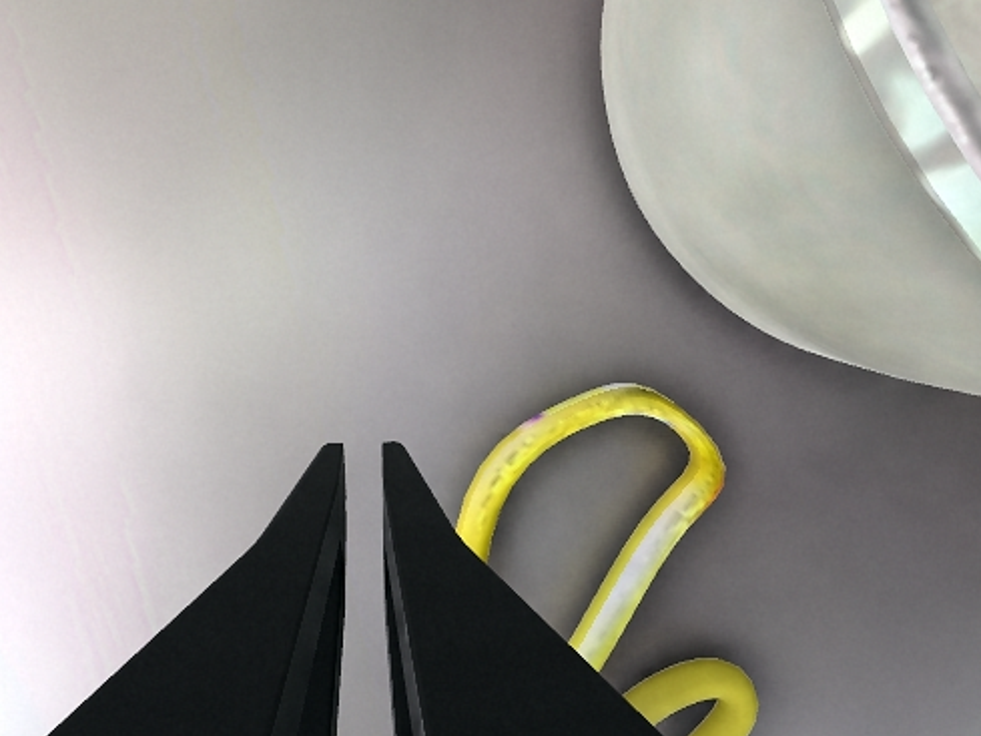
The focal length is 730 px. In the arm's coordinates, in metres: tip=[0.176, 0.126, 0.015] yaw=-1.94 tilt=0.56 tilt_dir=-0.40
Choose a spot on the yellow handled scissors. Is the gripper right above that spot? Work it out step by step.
Yellow handled scissors: at (602, 404)
Spot straight below the gripper: (364, 424)
Gap right in the picture ≈ 0.054 m
Gap up in the picture ≈ 0.005 m
Picture right, in the arm's axes = (cos(yaw), sin(yaw)) = (cos(-1.94), sin(-1.94)) = (-0.361, -0.933)
Picture up, in the arm's axes = (-sin(yaw), cos(yaw)) = (0.933, -0.361)
Move = gap right * picture right + gap up * picture up = 0.054 * (-0.361, -0.933) + 0.005 * (0.933, -0.361) = (-0.015, -0.052) m
New position = tip + move = (0.176, 0.126) + (-0.015, -0.052) = (0.161, 0.074) m
Length of the move = sqrt((-0.015)^2 + (-0.052)^2) = 0.054 m
Lined up (within 0.02 m)? 0.054 >= 0.02, so no
